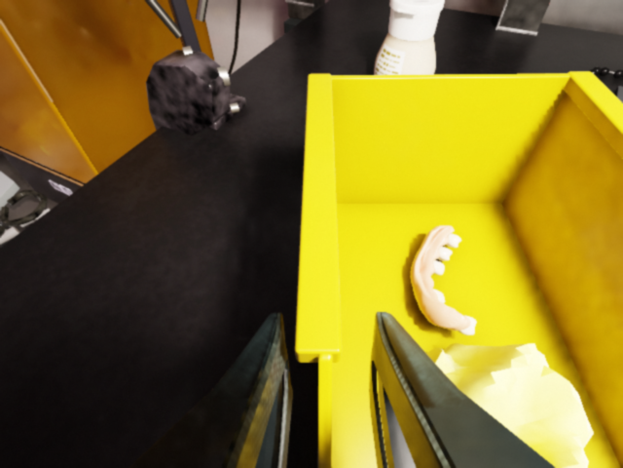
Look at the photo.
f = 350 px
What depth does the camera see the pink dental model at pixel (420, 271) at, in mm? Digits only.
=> 166
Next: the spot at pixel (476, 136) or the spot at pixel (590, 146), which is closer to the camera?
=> spot at pixel (590, 146)
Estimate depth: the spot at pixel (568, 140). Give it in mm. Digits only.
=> 147
